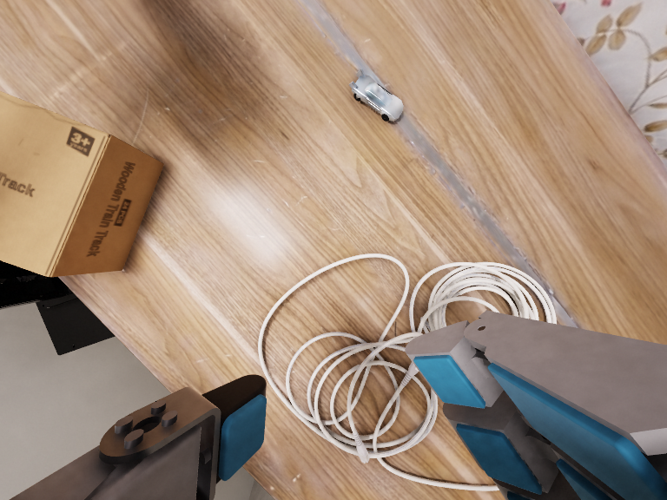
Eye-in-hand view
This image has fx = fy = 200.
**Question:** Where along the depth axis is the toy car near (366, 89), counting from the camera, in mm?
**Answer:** Approximately 248mm

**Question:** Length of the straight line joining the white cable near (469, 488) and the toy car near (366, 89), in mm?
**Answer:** Approximately 561mm

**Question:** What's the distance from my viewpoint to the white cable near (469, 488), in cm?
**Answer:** Approximately 28.4cm

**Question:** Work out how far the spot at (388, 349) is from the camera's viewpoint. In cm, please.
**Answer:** Approximately 27.7cm

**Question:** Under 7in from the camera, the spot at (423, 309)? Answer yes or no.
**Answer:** No

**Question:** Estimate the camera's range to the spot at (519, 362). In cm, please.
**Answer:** Approximately 5.5cm

